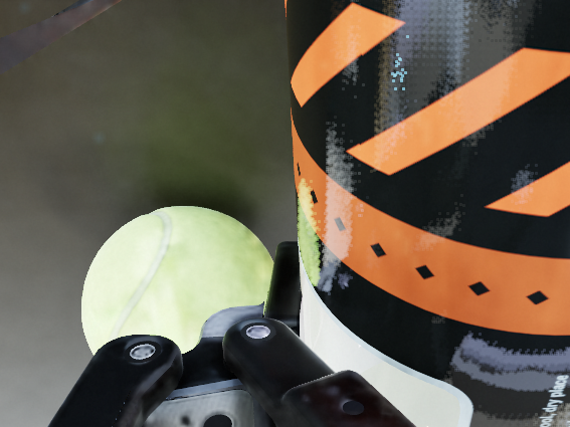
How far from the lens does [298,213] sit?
0.383 feet

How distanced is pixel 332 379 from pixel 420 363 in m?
0.015

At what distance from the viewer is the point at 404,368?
0.103 meters

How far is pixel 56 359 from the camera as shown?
356 millimetres

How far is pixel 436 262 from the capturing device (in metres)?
0.086

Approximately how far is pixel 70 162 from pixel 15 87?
0.110 feet

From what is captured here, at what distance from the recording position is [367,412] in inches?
3.46

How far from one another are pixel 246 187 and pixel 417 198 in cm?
15.6

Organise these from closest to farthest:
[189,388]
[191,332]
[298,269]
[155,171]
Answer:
[189,388] < [298,269] < [191,332] < [155,171]

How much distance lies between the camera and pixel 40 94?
0.206m

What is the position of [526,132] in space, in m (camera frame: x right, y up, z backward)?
(0.025, 0.008, -0.069)

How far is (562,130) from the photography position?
0.068 m

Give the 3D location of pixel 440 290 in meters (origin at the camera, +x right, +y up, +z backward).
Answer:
(0.021, -0.010, -0.089)

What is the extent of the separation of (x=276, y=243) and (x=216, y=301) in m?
0.062

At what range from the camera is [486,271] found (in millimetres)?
83

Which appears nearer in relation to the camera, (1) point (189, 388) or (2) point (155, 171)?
(1) point (189, 388)

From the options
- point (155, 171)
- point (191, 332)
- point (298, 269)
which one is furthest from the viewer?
point (155, 171)

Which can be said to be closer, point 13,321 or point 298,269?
point 298,269

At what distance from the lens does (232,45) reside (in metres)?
0.186

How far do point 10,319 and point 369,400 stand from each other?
27.2 centimetres

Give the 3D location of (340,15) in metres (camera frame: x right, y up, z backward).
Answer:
(0.006, 0.022, -0.076)

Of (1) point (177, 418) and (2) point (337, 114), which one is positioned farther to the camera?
(1) point (177, 418)
